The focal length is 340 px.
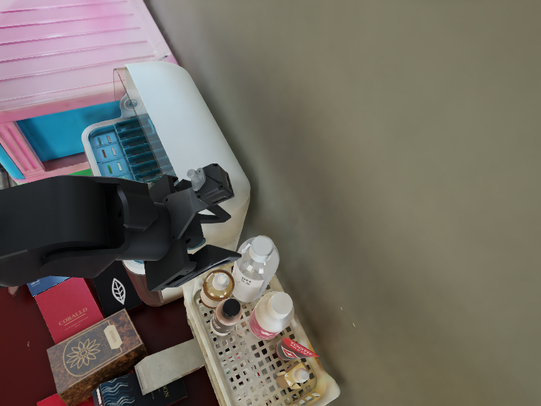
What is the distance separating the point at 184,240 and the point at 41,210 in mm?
113

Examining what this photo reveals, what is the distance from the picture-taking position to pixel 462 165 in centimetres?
25.0

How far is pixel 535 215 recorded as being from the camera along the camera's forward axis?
21.6 cm

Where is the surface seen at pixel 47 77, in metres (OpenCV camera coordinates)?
(-0.479, -0.270, 0.730)

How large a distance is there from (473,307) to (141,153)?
2.318 ft

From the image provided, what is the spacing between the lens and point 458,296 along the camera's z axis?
29.1cm

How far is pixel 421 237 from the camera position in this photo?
12.11 inches

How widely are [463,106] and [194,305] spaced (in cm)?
51.2

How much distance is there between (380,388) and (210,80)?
60.6 cm

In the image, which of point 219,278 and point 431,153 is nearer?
point 431,153

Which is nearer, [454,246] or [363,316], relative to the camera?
[454,246]

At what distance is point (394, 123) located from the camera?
0.968 feet

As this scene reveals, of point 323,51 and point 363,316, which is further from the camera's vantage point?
point 363,316

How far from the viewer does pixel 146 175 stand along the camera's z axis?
0.74 meters

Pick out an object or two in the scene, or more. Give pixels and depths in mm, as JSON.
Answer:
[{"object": "white long box", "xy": [170, 368], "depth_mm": 715}, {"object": "white bottle", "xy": [261, 320], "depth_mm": 503}, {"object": "pinkish red box", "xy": [63, 315], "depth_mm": 789}]

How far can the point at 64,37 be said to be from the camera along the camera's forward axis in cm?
79.9

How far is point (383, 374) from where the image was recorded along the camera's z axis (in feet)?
1.43

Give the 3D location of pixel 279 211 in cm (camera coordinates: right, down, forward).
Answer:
(1.5, 1.4, 57.6)
